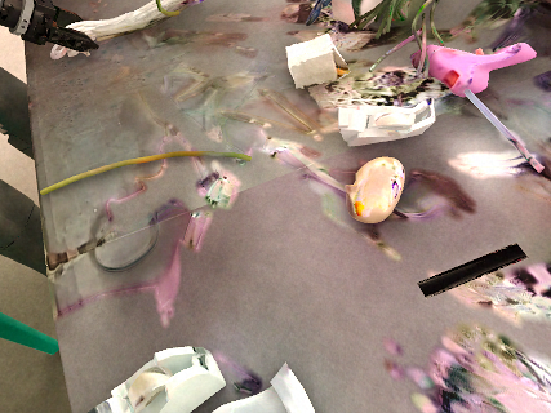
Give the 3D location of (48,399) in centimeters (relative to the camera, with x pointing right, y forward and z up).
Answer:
(-54.5, 134.5, -46.3)

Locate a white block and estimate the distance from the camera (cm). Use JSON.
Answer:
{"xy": [318, 52], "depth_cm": 70.9}

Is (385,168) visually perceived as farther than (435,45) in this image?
No

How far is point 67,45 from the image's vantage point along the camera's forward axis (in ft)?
2.682

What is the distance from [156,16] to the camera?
85.8cm

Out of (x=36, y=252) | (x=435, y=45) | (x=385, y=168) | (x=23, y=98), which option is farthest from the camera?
(x=23, y=98)

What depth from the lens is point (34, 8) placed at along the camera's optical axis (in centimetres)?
78.4

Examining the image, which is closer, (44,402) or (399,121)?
(399,121)

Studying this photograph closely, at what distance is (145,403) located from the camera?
487 millimetres

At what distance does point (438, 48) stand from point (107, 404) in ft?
1.826

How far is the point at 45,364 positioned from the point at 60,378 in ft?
0.197

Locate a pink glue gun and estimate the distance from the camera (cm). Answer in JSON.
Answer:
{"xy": [465, 69], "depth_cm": 67.7}

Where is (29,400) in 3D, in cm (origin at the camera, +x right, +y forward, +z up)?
(-59.4, 135.1, -46.8)

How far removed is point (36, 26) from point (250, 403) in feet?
1.994

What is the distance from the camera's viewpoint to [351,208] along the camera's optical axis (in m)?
0.598

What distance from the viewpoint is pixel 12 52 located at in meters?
2.165

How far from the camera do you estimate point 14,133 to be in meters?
1.055

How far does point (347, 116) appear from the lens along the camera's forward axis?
2.126 feet

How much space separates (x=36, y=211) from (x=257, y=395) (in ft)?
1.978

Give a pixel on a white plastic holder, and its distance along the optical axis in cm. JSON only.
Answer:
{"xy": [373, 127], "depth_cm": 65.0}
